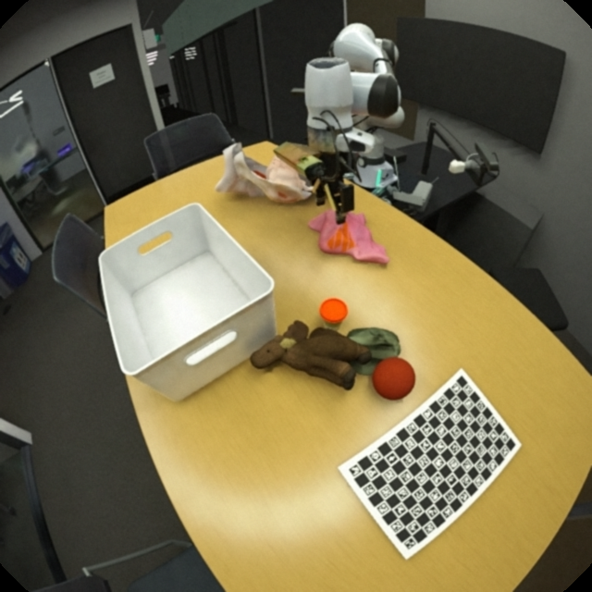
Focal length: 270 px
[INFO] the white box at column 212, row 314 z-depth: 610 millimetres.
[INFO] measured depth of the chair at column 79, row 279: 685 millimetres.
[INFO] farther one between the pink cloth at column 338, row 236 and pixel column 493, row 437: The pink cloth at column 338, row 236.
